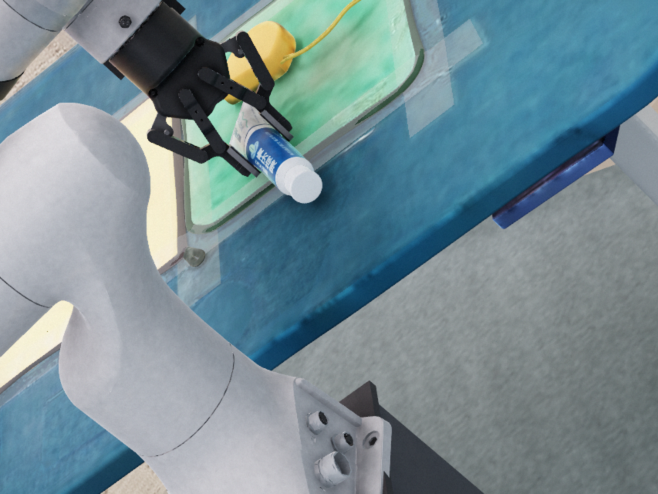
Compute the depth of the yellow tape measure at [269, 47] in camera coordinates. Answer in a sentence.
The z-distance from the camera to the yellow tape measure at [269, 47] is 2.40 m.
Which lies at the greater depth: the spot at pixel [82, 161] or the spot at pixel [220, 289]? Answer in a sentence.
Between the spot at pixel [82, 161] and the spot at pixel [220, 289], the object deeper in the scene is the spot at pixel [220, 289].
Looking at this photo, what's the depth of the spot at pixel [255, 157]? Answer in a sentence.
Looking through the camera, the spot at pixel [255, 157] is about 2.28 m away.
